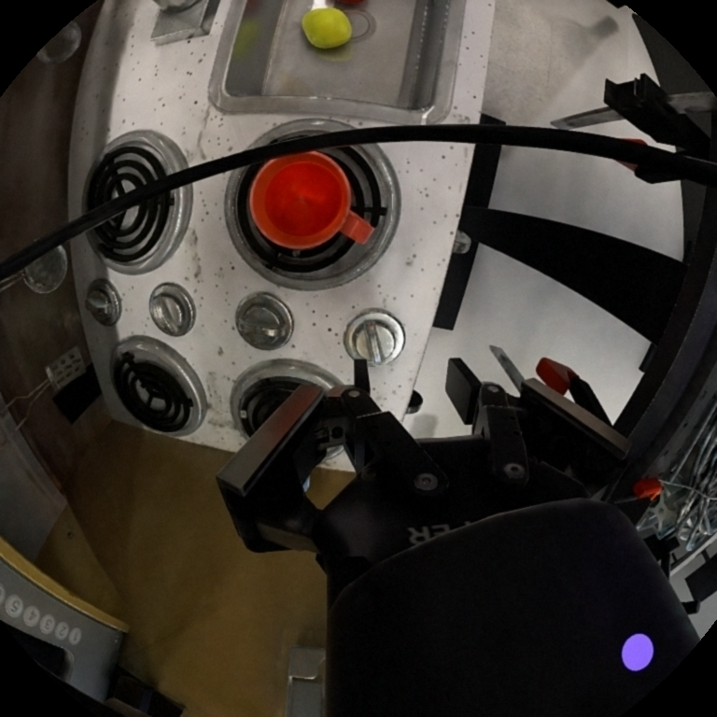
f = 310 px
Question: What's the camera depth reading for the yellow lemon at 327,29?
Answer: 148 mm.

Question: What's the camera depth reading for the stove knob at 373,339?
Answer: 240 mm.

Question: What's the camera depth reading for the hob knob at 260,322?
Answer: 241 mm.

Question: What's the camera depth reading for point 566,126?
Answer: 178 mm.

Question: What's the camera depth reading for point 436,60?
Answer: 145 mm.

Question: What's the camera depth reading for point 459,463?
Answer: 85 mm.

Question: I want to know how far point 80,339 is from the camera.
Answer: 255 mm.

